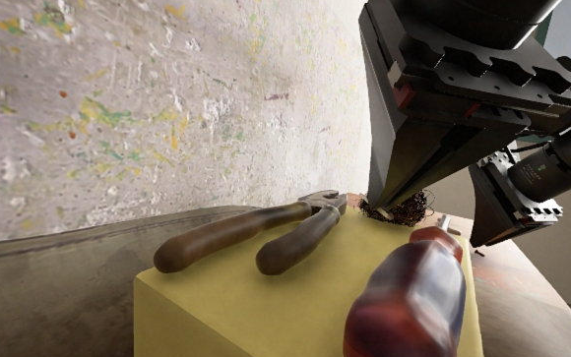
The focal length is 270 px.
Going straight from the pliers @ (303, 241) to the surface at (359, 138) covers 80.9 cm.
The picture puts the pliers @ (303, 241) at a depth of 13.2 cm.
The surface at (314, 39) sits 49.8 cm from the camera.
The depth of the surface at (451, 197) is 198.7 cm.
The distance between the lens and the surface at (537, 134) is 29.6 cm.
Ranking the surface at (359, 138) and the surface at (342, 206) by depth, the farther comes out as the surface at (359, 138).
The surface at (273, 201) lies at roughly 47.2 cm from the camera.
